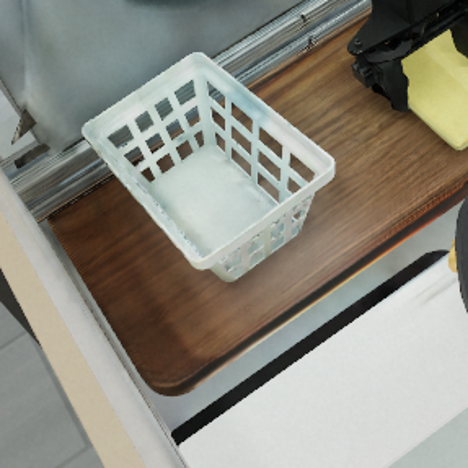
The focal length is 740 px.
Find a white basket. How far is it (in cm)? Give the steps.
Pixel: (227, 225)
Edge pixels: (150, 80), (287, 241)
Span in the image = √((287 - 150)² + (241 - 80)²) = 211 px
Real span ≈ 14.4 cm
Distance = focal length × real span / span in the image = 740 × 14.4 / 211 = 50.5 cm
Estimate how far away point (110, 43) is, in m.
0.482
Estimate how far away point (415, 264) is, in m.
0.333
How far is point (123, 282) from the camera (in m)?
0.481
